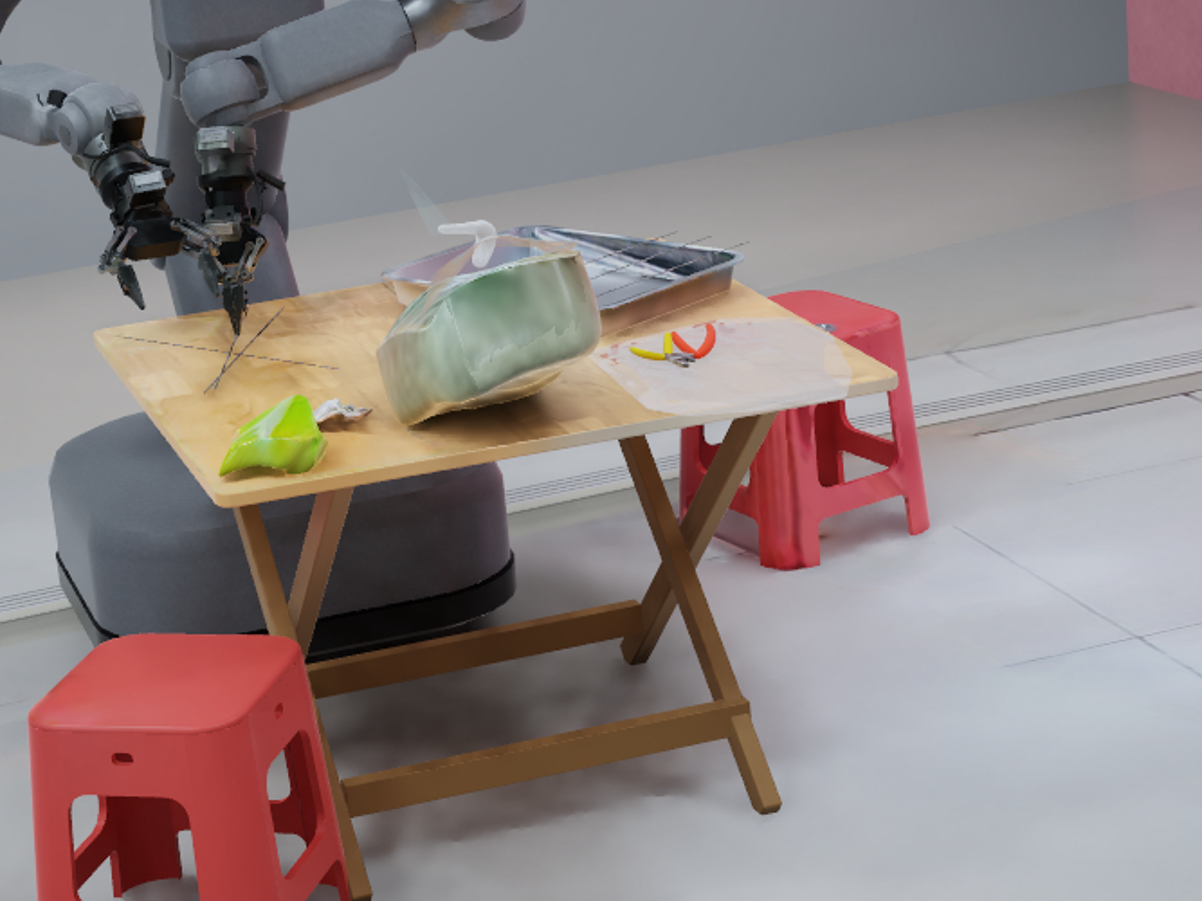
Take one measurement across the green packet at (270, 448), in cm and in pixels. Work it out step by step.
Actual span ≈ 11.7 cm
Opposite edges: (218, 475), (316, 425)
Span in pixels = √((316 - 218)² + (475 - 425)²) = 110 px
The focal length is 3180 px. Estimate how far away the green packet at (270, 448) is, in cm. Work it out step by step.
Distance from the camera = focal length · actual span / span in pixels = 3180 · 11.7 / 110 = 338.2 cm
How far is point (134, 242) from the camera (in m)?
3.660
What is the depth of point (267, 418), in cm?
339.6
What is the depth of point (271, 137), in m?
4.307
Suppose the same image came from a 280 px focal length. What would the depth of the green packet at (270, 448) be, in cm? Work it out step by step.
Distance from the camera = focal length · actual span / span in pixels = 280 · 11.7 / 110 = 29.8 cm
